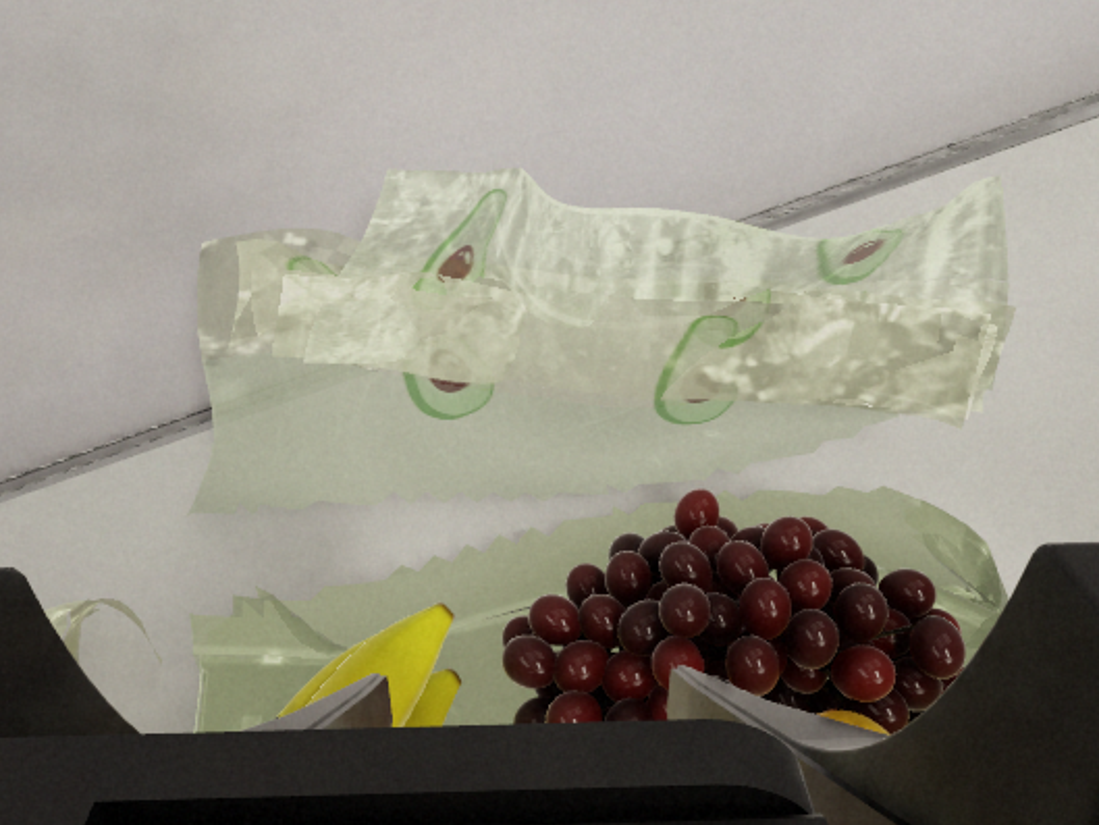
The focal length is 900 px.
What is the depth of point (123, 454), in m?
0.458
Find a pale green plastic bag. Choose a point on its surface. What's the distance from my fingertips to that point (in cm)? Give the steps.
Where the fingertips would meet: at (529, 691), depth ≈ 15.2 cm
Pale green plastic bag: at (759, 366), depth ≈ 38.8 cm
Forward = object depth - fingertip depth = 38.8 - 15.2 = 23.6 cm
Right of the fingertips ≈ 9.8 cm
Down from the fingertips ≈ -4.0 cm
Distance = sqrt(forward^2 + right^2 + down^2) = sqrt(23.6^2 + 9.8^2 + (-4.0)^2) = 25.9 cm
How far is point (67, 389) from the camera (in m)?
0.426
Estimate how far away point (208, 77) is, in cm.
34.6
